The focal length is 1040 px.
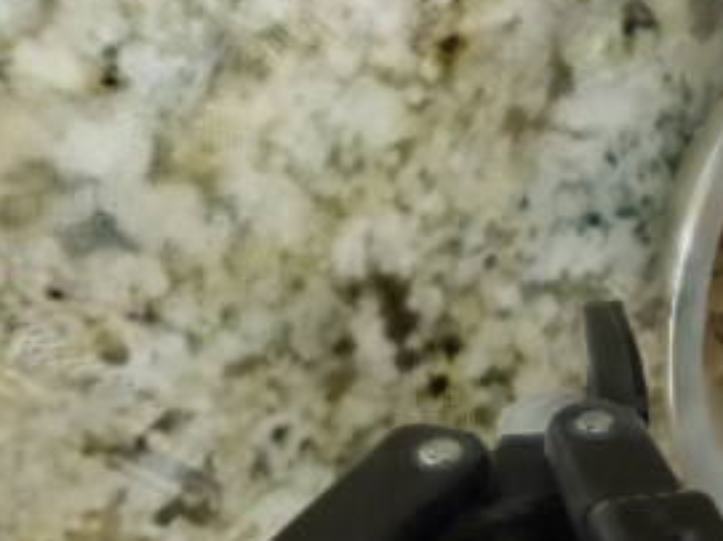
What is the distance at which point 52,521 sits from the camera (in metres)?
0.195

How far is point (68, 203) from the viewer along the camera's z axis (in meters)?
0.179

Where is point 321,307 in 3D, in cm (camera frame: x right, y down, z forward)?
(-0.7, 0.7, 20.1)

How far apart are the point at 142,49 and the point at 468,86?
6.0cm

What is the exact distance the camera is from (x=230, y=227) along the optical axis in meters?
0.190

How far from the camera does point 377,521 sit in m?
0.107

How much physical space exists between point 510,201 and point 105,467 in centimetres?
8.9

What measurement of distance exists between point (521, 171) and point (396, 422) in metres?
0.057

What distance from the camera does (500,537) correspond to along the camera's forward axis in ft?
0.386

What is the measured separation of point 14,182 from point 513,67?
9.0 centimetres

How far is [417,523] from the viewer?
0.109 meters

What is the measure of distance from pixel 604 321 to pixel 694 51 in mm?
89

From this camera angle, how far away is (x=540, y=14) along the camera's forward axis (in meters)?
0.198

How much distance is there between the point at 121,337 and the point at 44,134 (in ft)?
0.122

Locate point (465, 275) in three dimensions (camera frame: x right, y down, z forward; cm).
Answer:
(2.1, 0.1, 21.0)

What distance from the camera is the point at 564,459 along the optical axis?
0.114 metres

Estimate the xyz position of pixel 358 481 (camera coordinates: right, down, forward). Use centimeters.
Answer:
(0.0, 2.2, 11.4)

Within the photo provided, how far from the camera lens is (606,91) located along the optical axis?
0.209 m
